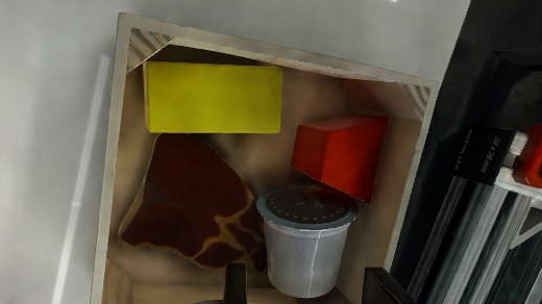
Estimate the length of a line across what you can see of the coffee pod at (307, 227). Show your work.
Physical span ~ 6.0 cm
Opposite edges: (307, 184), (307, 297)
Span in the image = 297 - 184 = 113 px
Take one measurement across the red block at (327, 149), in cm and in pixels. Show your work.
Physical span ~ 4.4 cm
Opposite edges: (295, 142), (378, 160)
Span in the image = sqrt((378 - 295)**2 + (160 - 142)**2) = 85 px
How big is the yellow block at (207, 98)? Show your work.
Physical span ~ 6.1 cm
Opposite edges: (143, 96), (281, 102)
Span in the image = sqrt((281 - 143)**2 + (102 - 96)**2) = 138 px
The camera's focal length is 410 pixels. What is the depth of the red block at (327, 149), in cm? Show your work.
Depth = focal length * physical span / span in the image = 410 * 4.4 / 85 = 21.2 cm
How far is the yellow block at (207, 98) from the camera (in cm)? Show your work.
Depth = focal length * physical span / span in the image = 410 * 6.1 / 138 = 18.1 cm
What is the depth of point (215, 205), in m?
0.216
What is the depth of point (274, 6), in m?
0.210
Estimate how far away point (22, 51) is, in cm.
18.9
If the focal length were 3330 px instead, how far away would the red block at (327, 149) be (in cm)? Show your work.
Depth = focal length * physical span / span in the image = 3330 * 4.4 / 85 = 172.4 cm
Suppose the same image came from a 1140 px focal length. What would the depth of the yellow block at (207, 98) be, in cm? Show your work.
Depth = focal length * physical span / span in the image = 1140 * 6.1 / 138 = 50.4 cm
